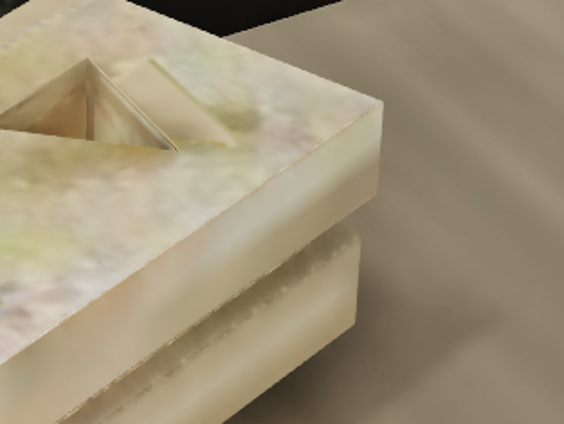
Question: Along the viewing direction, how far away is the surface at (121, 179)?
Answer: Estimated at 487 millimeters.

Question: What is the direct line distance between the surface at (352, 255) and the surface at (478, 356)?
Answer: Around 29 millimeters.

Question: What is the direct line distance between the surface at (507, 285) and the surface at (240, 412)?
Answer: Looks like 51 millimeters.

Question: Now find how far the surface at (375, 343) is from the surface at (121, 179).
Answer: About 65 millimeters, straight-line.

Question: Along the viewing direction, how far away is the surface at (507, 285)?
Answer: 550 millimeters or so.

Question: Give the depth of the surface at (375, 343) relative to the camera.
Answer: Roughly 537 millimeters.

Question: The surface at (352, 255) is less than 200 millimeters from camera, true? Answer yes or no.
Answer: No.

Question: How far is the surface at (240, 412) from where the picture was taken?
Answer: Around 523 millimeters.

